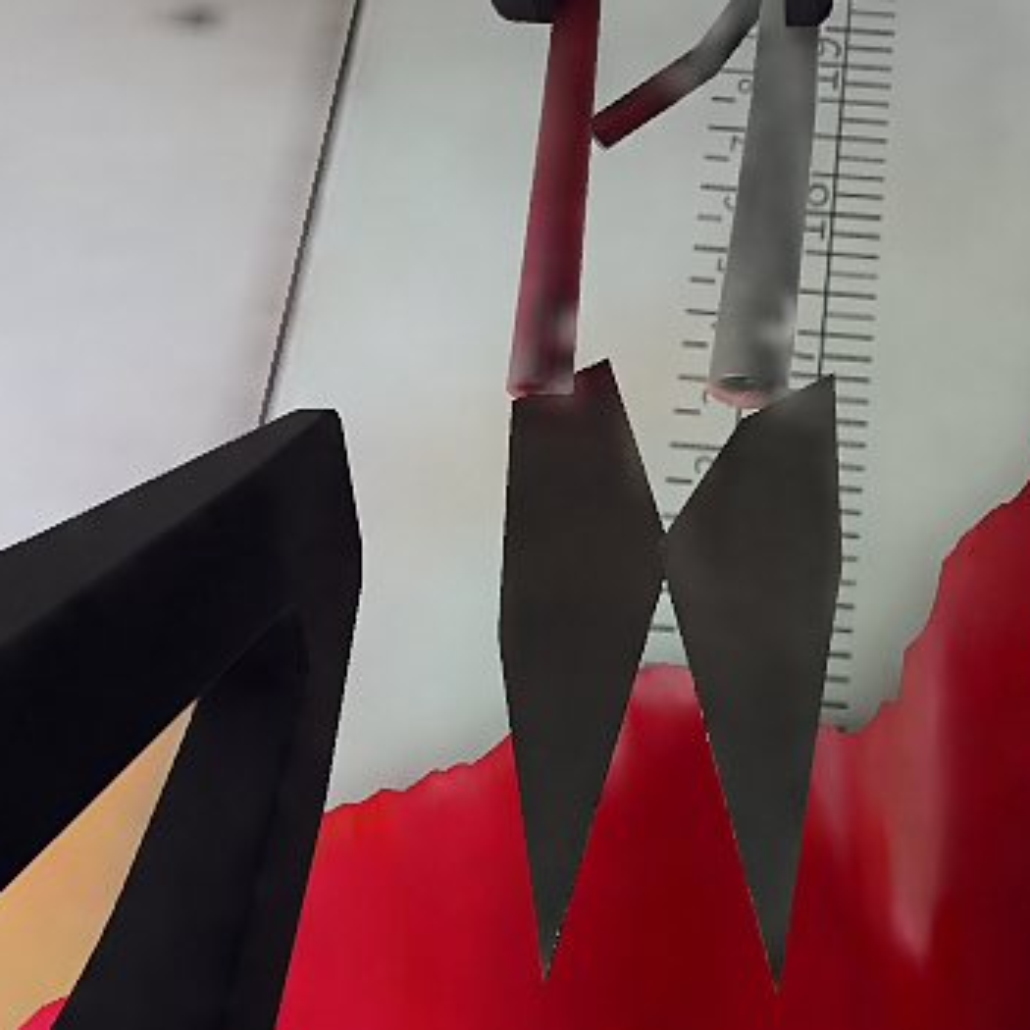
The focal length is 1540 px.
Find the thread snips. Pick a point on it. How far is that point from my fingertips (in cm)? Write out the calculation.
Where the fingertips would meet: at (705, 485), depth ≈ 10.8 cm
Thread snips: at (784, 525), depth ≈ 11.1 cm
Ahead = object depth - fingertip depth = 11.1 - 10.8 = 0.3 cm
Right of the fingertips ≈ 0.6 cm
Down from the fingertips ≈ 0.3 cm
Straight-line distance = √(ahead² + right² + down²) = √(0.3² + 0.6² + 0.3²) = 0.7 cm
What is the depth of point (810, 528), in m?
0.111
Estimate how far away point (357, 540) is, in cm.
10.9
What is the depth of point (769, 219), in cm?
11.6
